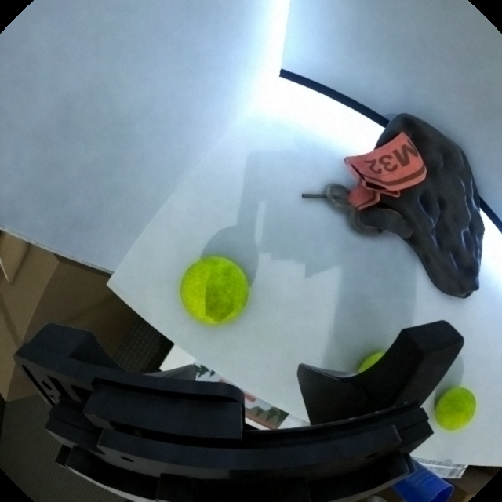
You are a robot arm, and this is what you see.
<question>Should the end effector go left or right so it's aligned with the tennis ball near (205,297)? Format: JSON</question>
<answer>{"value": "left"}</answer>
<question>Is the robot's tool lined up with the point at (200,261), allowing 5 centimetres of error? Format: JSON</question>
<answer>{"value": false}</answer>
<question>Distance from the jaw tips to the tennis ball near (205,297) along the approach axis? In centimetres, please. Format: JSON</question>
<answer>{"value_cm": 5.2}</answer>
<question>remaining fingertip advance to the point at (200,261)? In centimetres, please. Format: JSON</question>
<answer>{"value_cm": 8.2}</answer>
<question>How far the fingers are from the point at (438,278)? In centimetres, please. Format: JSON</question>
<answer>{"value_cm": 28.9}</answer>
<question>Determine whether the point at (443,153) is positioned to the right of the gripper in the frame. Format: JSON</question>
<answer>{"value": true}</answer>
